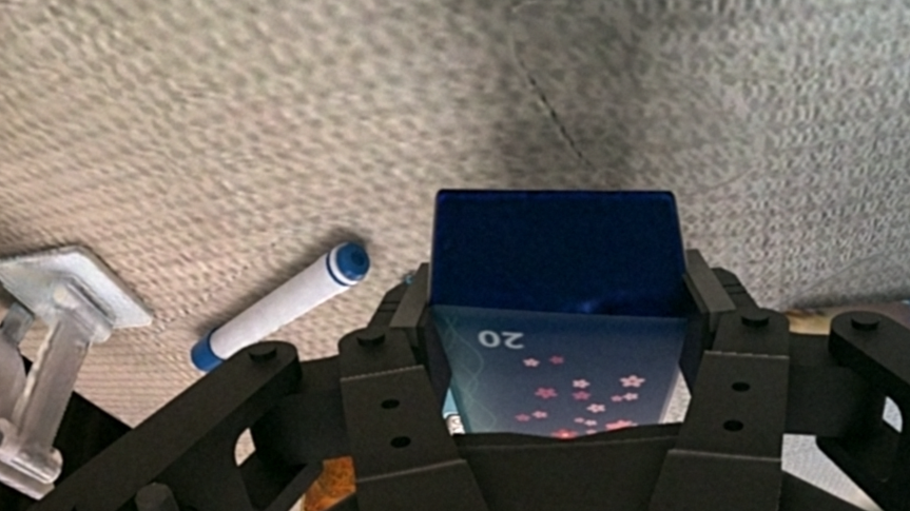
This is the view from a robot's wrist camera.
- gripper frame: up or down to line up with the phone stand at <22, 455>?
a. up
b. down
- b
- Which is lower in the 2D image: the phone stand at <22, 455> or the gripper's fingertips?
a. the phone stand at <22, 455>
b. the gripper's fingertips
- a
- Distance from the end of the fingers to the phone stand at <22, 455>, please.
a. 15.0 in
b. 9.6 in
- b
